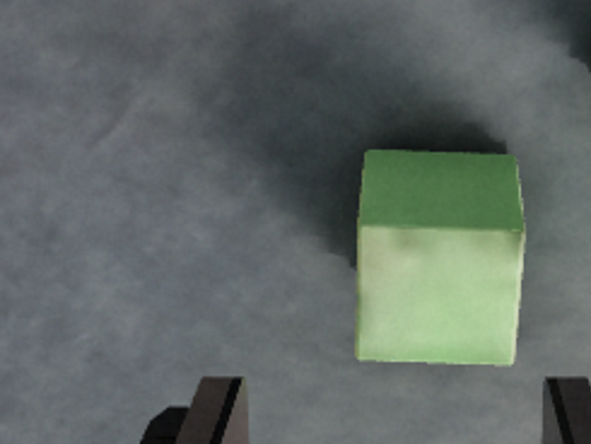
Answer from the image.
[INFO] deeper object, the spot at pixel (3, 290) vs the green cube seen at (464, 259): the spot at pixel (3, 290)
[INFO] 3D dist the green cube seen at (464, 259) to the spot at pixel (582, 119): 4.7 cm
[INFO] the spot at pixel (244, 266) to the spot at pixel (158, 184) straight line: 2.9 cm
[INFO] distance the spot at pixel (3, 290) to the spot at pixel (162, 208): 4.7 cm
[INFO] the spot at pixel (158, 184) distance from lens: 31.5 cm
[INFO] the spot at pixel (582, 119) depth (from camera): 29.6 cm
